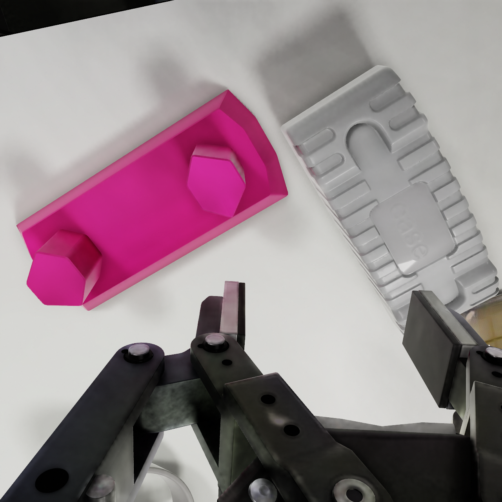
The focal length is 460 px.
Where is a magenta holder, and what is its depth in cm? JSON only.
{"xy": [210, 168], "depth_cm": 20.9}
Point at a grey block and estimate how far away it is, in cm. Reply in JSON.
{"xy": [395, 167], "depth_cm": 21.2}
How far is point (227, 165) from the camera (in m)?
0.207
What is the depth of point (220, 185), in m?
0.212
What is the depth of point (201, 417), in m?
0.119
